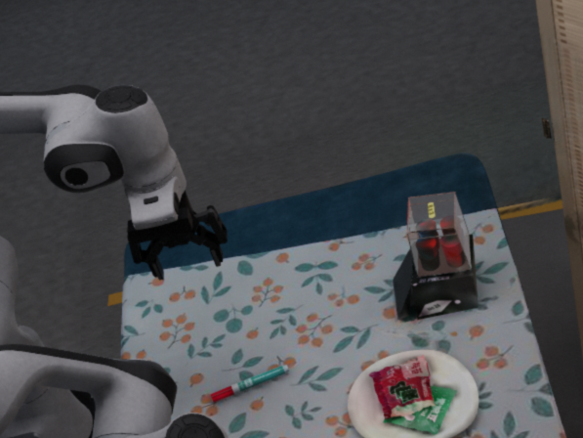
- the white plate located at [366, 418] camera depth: 210 cm
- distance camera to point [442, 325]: 222 cm
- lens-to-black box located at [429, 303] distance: 222 cm
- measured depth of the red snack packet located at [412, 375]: 212 cm
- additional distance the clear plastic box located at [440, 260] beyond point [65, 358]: 60 cm
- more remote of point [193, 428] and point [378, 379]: Point [378, 379]
